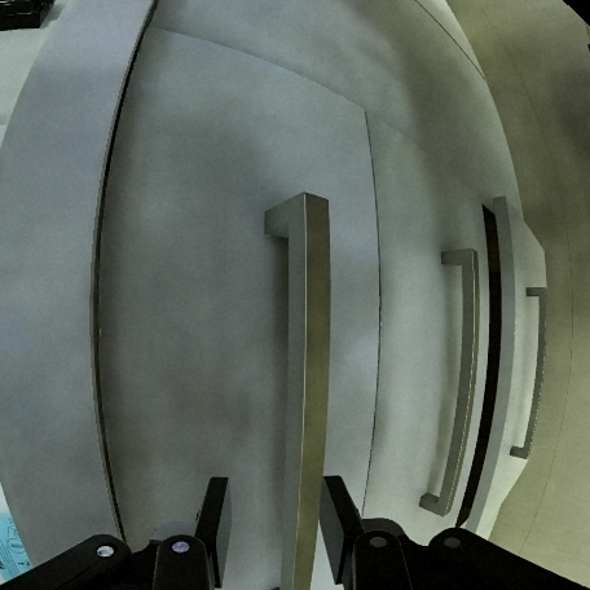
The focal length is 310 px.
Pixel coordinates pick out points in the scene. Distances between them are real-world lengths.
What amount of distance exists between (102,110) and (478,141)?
502mm

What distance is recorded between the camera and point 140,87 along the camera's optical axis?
109mm

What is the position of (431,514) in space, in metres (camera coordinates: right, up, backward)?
(0.155, -0.227, -0.252)

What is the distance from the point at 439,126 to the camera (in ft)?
0.976

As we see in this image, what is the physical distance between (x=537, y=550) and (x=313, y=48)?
3.419 feet

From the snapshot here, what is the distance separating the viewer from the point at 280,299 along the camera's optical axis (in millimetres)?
146

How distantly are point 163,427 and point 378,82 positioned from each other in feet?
1.003

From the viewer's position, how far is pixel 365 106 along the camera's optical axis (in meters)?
0.212

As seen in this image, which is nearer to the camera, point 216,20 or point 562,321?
point 216,20

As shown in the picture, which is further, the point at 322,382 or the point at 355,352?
the point at 355,352

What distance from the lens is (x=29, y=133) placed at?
0.063m

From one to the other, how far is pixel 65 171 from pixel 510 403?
0.436 meters

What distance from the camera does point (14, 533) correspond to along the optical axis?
0.444 feet

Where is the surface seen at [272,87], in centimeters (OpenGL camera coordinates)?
(-1.0, 12.1, -15.3)

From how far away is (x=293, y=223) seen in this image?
0.125m

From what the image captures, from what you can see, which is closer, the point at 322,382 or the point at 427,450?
the point at 322,382

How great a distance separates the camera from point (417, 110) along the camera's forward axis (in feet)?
0.880
